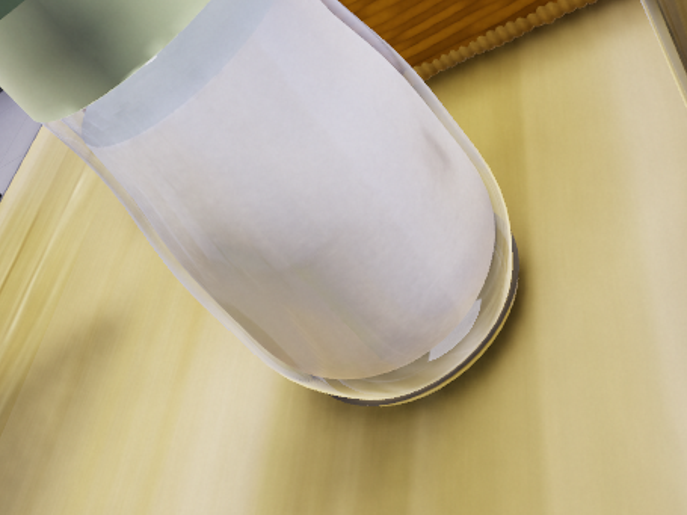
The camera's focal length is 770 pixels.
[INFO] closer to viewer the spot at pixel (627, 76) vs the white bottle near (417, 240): white bottle near (417, 240)
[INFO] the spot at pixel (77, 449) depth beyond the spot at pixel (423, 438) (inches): 2.5
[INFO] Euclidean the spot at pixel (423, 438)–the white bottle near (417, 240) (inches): 1.7
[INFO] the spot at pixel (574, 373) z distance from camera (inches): 5.4
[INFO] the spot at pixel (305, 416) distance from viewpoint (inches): 6.7
